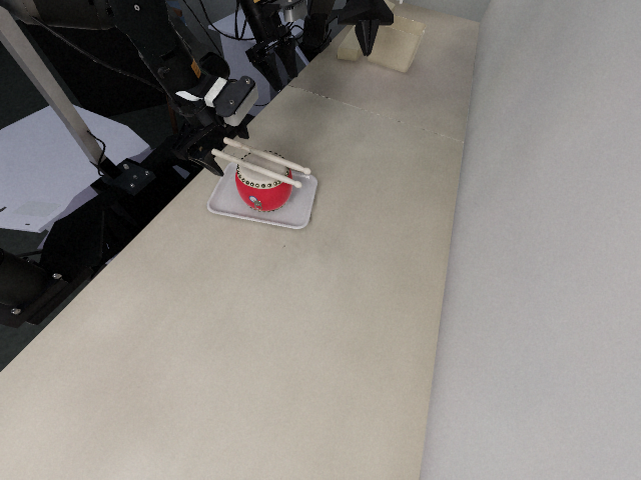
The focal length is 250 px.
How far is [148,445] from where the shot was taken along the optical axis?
38.6cm

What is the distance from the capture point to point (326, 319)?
20.40 inches

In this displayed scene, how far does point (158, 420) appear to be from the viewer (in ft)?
1.324

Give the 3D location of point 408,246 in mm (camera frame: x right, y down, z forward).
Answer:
(225, 17, 639)

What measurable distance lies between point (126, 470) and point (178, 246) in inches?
15.20

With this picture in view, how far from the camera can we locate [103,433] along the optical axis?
0.388m

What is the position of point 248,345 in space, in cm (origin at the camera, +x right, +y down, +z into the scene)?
(-13.7, 20.2, 47.6)

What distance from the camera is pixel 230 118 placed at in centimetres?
34.7

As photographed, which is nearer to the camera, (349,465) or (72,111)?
(349,465)

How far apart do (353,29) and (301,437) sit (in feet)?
5.362

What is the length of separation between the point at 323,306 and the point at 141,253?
16.44 inches

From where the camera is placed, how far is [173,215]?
61.3 centimetres

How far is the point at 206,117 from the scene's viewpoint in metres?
0.375

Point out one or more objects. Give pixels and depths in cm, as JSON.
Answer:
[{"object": "wooden drumstick", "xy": [215, 151], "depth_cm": 57.1}, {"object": "red drum", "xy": [247, 181], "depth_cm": 55.6}]

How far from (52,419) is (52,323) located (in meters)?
0.164

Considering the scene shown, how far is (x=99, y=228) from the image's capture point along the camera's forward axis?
55.2 cm

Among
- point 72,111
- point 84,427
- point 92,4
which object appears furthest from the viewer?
point 72,111

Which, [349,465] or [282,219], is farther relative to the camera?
[282,219]
